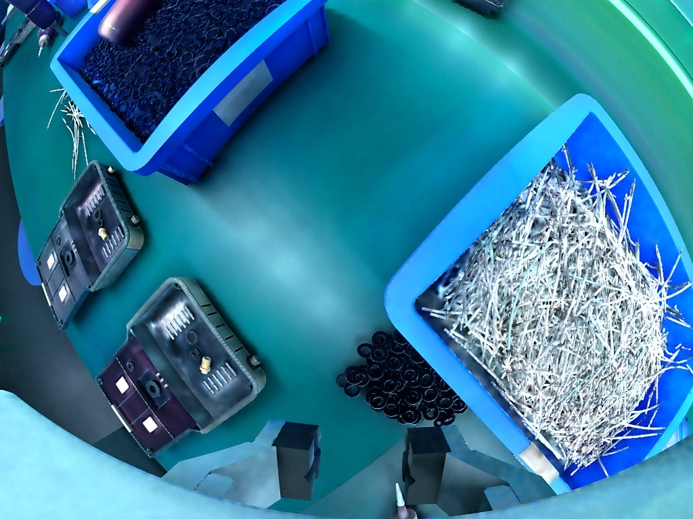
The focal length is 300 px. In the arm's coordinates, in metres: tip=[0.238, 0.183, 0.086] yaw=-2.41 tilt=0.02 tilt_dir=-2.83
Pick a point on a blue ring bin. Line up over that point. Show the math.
Blue ring bin: at (217, 100)
Spot straight below the gripper: (364, 351)
Error right in the image ≈ -0.084 m
Error up in the image ≈ 0.146 m
Image right, in the arm's axes = (cos(yaw), sin(yaw)) = (cos(-2.41), sin(-2.41)) = (-0.744, -0.668)
Image up, in the arm's axes = (-sin(yaw), cos(yaw)) = (0.668, -0.744)
Move = error right × image right + error up × image up = -0.084 × (-0.744, -0.668) + 0.146 × (0.668, -0.744) = (0.160, -0.053) m
Goal = tip + move = (0.238, 0.183) + (0.160, -0.053) = (0.398, 0.130) m
Distance to move = √(0.160² + (-0.053)²) = 0.169 m
Already lined up (within 0.02 m)? 0.169 ≥ 0.02, so no
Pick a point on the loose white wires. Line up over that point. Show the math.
Loose white wires: at (78, 113)
Spot straight below the gripper: (364, 351)
Error right in the image ≈ -0.320 m
Error up in the image ≈ 0.220 m
Image right, in the arm's axes = (cos(yaw), sin(yaw)) = (cos(-2.41), sin(-2.41)) = (-0.744, -0.668)
Image up, in the arm's axes = (-sin(yaw), cos(yaw)) = (0.668, -0.744)
Move = error right × image right + error up × image up = -0.320 × (-0.744, -0.668) + 0.220 × (0.668, -0.744) = (0.385, 0.050) m
Goal = tip + move = (0.238, 0.183) + (0.385, 0.050) = (0.623, 0.233) m
Distance to move = √(0.385² + 0.050²) = 0.388 m
Already lined up (within 0.02 m)? 0.388 ≥ 0.02, so no
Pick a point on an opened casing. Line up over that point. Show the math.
Opened casing: at (147, 379)
Spot straight below the gripper: (364, 351)
Error right in the image ≈ -0.162 m
Error up in the image ≈ -0.035 m
Image right, in the arm's axes = (cos(yaw), sin(yaw)) = (cos(-2.41), sin(-2.41)) = (-0.744, -0.668)
Image up, in the arm's axes = (-sin(yaw), cos(yaw)) = (0.668, -0.744)
Move = error right × image right + error up × image up = -0.162 × (-0.744, -0.668) + (-0.035) × (0.668, -0.744) = (0.097, 0.134) m
Goal = tip + move = (0.238, 0.183) + (0.097, 0.134) = (0.335, 0.317) m
Distance to move = √(0.097² + 0.134²) = 0.165 m
Already lined up (within 0.02 m)? 0.165 ≥ 0.02, so no
